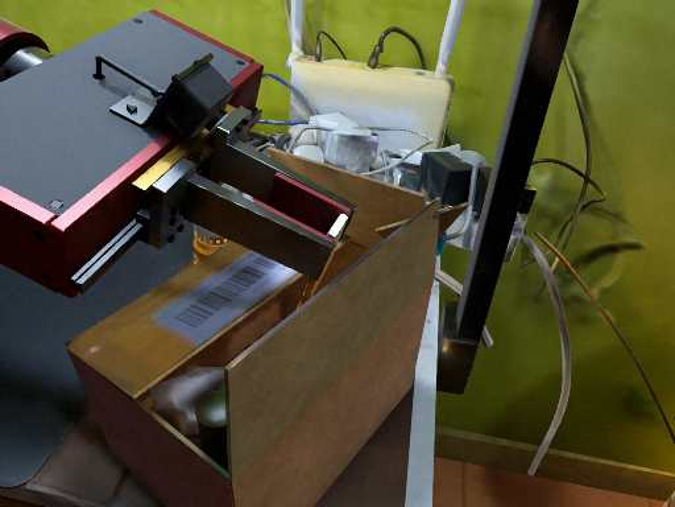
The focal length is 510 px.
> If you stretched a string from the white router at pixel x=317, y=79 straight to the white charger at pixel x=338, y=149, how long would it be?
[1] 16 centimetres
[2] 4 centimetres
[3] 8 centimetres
[1]
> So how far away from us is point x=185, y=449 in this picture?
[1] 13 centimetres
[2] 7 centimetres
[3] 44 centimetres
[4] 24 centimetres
[4]
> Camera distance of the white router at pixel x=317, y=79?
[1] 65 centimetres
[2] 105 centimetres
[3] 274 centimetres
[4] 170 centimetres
[1]
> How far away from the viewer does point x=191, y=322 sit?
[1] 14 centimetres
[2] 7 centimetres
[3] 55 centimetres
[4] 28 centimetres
[4]
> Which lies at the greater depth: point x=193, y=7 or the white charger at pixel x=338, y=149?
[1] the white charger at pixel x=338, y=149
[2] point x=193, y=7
[2]
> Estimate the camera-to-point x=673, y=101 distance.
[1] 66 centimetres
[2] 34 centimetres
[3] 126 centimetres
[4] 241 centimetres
[1]
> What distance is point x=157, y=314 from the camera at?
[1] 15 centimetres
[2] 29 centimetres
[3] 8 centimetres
[2]
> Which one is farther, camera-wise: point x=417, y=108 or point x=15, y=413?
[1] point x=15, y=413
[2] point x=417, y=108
[2]
